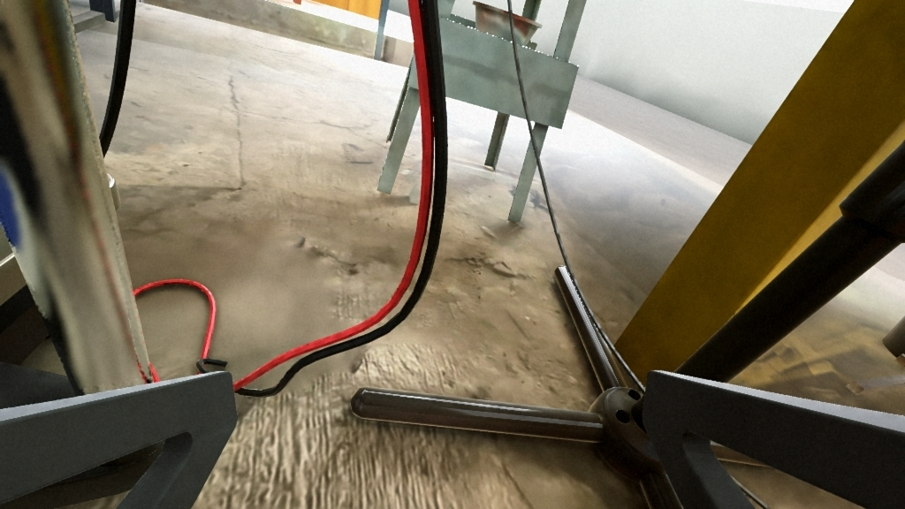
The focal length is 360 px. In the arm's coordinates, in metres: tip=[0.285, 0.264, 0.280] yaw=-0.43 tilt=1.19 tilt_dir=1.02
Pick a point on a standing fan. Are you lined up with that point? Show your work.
Standing fan: at (832, 252)
Spot straight below the gripper: below the picture
Error right in the picture ≈ 0.303 m
Error up in the picture ≈ 0.174 m
Picture right, in the arm's axes = (cos(yaw), sin(yaw)) = (cos(-0.43), sin(-0.43)) = (0.909, -0.417)
Picture up, in the arm's axes = (-sin(yaw), cos(yaw)) = (0.417, 0.909)
Move = error right × picture right + error up × picture up = 0.303 × (0.909, -0.417) + 0.174 × (0.417, 0.909) = (0.348, 0.032) m
Target = tip + move = (0.285, 0.264) + (0.348, 0.032) = (0.633, 0.296) m
Distance to move = √(0.348² + 0.032²) = 0.349 m
Lined up (within 0.02 m)? 0.349 ≥ 0.02, so no
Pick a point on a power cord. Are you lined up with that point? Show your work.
Power cord: at (114, 102)
Spot straight below the gripper: below the picture
Error right in the picture ≈ -0.199 m
Error up in the picture ≈ 0.176 m
Picture right, in the arm's axes = (cos(yaw), sin(yaw)) = (cos(-0.43), sin(-0.43)) = (0.909, -0.417)
Picture up, in the arm's axes = (-sin(yaw), cos(yaw)) = (0.417, 0.909)
Move = error right × picture right + error up × picture up = -0.199 × (0.909, -0.417) + 0.176 × (0.417, 0.909) = (-0.107, 0.243) m
Target = tip + move = (0.285, 0.264) + (-0.107, 0.243) = (0.178, 0.507) m
Distance to move = √((-0.107)² + 0.243²) = 0.266 m
Lined up (within 0.02 m)? 0.266 ≥ 0.02, so no
